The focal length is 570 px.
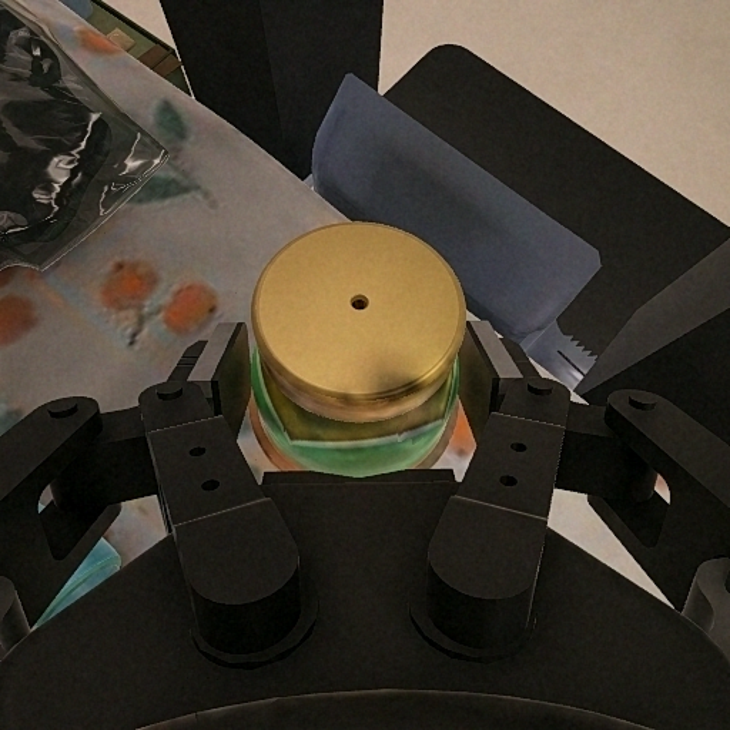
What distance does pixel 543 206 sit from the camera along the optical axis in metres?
0.893

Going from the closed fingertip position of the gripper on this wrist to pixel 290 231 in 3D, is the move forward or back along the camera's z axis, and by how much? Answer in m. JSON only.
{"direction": "forward", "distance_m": 0.094}

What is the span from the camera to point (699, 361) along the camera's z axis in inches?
14.05

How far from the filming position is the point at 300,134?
0.551m

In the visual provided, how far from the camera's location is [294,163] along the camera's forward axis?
0.578m

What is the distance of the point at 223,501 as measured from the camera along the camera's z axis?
0.075 metres

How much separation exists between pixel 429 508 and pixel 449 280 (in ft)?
0.198

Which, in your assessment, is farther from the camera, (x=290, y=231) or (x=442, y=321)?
(x=290, y=231)

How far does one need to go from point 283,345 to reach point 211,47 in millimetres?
480

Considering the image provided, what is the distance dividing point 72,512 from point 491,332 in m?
0.102

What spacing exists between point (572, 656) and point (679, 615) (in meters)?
0.016

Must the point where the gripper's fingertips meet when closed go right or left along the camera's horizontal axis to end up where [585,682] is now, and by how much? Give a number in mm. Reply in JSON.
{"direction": "right", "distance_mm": 26}

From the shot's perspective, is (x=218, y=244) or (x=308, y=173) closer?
(x=218, y=244)

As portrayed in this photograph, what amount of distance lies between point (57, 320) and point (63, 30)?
15.1 cm

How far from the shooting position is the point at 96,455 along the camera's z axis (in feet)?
0.346

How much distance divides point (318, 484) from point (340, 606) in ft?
0.079

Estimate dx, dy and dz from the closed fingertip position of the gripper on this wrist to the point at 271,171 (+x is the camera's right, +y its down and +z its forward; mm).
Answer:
(-40, -86, 103)

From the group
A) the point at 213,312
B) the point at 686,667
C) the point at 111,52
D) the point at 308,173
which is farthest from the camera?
the point at 308,173

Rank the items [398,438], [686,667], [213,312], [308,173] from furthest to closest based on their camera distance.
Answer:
1. [308,173]
2. [213,312]
3. [398,438]
4. [686,667]

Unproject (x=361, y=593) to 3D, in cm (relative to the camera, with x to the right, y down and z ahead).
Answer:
(0.0, 2.8, 6.9)

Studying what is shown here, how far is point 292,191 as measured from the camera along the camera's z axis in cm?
25.6

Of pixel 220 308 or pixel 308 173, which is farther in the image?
pixel 308 173

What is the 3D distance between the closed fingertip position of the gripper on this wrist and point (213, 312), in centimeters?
10.5

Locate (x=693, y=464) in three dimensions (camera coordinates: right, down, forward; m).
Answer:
(0.053, 0.016, 0.091)

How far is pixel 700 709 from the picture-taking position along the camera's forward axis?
0.056m

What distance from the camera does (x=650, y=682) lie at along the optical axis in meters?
0.059

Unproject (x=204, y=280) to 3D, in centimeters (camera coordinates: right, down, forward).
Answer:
(-6.9, -3.6, 24.3)
